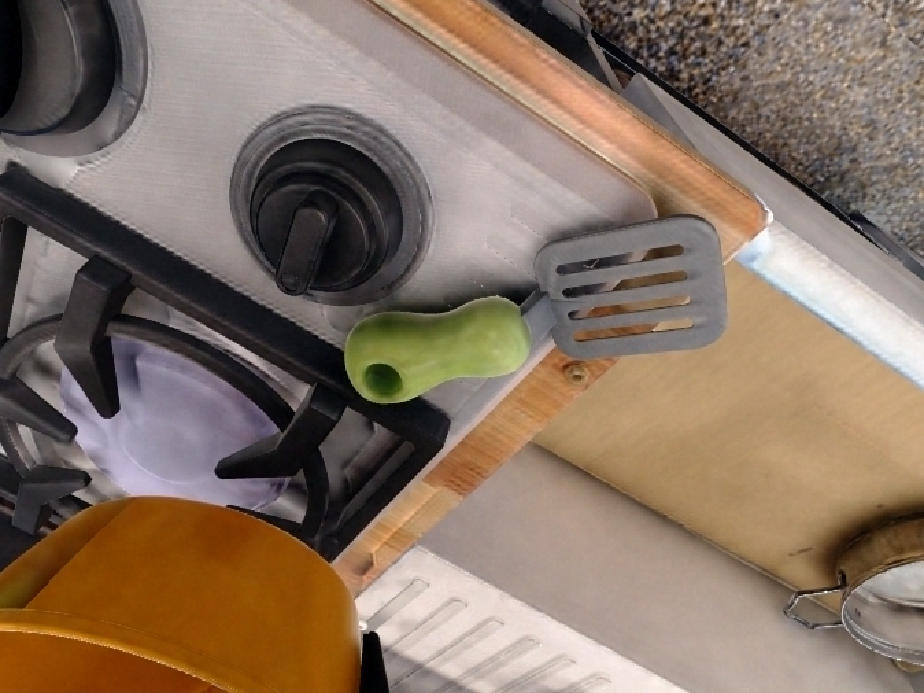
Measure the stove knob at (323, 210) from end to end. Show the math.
Real size ≈ 3.5 cm
Endpoints: (290, 142), (359, 285)
Apparent size = sqrt((359 - 290)^2 + (285 - 142)^2) = 159 px
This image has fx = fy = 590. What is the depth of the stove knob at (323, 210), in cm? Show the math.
Distance from the camera = focal length * real size / apparent size = 590 * 3.5 / 159 = 13.0 cm
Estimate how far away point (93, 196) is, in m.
0.15
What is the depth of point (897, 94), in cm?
55.4
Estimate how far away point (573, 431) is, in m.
0.30
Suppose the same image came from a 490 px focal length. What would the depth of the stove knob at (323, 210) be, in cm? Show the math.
Distance from the camera = focal length * real size / apparent size = 490 * 3.5 / 159 = 10.8 cm
